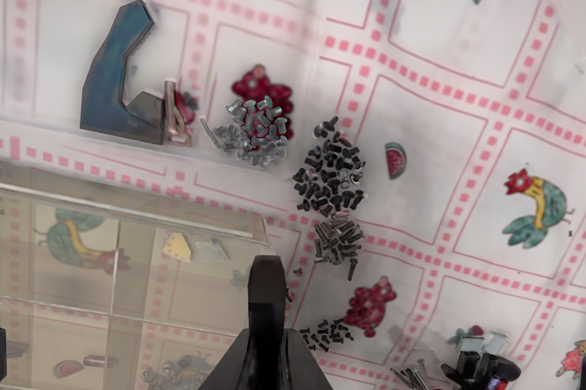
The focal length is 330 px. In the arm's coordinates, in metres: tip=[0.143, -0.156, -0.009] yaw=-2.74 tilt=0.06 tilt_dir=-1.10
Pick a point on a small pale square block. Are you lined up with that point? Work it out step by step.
Small pale square block: pixel (497, 343)
Where the gripper would land: (269, 282)
Error right in the image ≈ 0.131 m
Error up in the image ≈ -0.063 m
Image right, in the arm's axes = (cos(yaw), sin(yaw)) = (cos(-2.74), sin(-2.74)) = (-0.920, -0.391)
Image up, in the arm's axes = (-sin(yaw), cos(yaw)) = (0.391, -0.920)
Move = error right × image right + error up × image up = 0.131 × (-0.920, -0.391) + (-0.063) × (0.391, -0.920) = (-0.145, 0.007) m
Target = tip + move = (0.143, -0.156) + (-0.145, 0.007) = (-0.002, -0.149) m
Distance to move = √((-0.145)² + 0.007²) = 0.145 m
Lined up (within 0.02 m)? 0.145 ≥ 0.02, so no
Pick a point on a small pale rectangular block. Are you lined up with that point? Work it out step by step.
Small pale rectangular block: pixel (477, 341)
Where the gripper would land: (269, 282)
Error right in the image ≈ 0.121 m
Error up in the image ≈ -0.063 m
Image right, in the arm's axes = (cos(yaw), sin(yaw)) = (cos(-2.74), sin(-2.74)) = (-0.920, -0.391)
Image up, in the arm's axes = (-sin(yaw), cos(yaw)) = (0.391, -0.920)
Move = error right × image right + error up × image up = 0.121 × (-0.920, -0.391) + (-0.063) × (0.391, -0.920) = (-0.136, 0.011) m
Target = tip + move = (0.143, -0.156) + (-0.136, 0.011) = (0.007, -0.145) m
Distance to move = √((-0.136)² + 0.011²) = 0.136 m
Lined up (within 0.02 m)? 0.136 ≥ 0.02, so no
